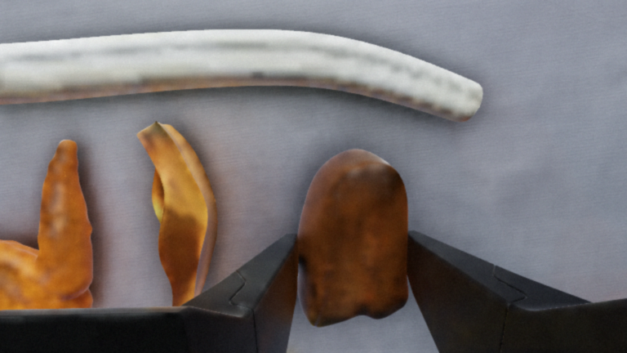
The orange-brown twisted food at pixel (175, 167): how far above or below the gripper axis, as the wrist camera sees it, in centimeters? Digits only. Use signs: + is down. -2.8
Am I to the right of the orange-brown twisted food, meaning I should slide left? Yep.
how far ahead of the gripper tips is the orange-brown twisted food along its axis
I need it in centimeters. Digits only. 0.5
